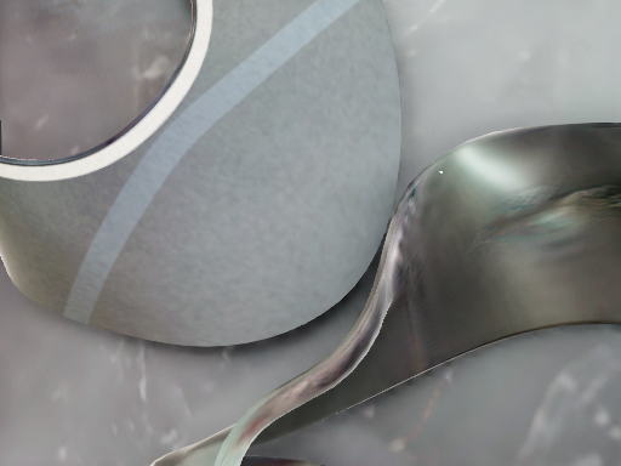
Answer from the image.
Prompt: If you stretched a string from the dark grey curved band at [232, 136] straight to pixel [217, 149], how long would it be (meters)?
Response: Around 0.006m.

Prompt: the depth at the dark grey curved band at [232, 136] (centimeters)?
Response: The camera is 20.6cm from the dark grey curved band at [232, 136].

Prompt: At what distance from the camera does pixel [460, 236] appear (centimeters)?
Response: It's about 18.8cm away.

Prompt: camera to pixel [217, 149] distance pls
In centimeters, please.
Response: About 20.6cm from the camera.

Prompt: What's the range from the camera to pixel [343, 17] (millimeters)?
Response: It's roughly 211mm from the lens.

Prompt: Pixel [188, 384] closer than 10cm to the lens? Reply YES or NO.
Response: NO

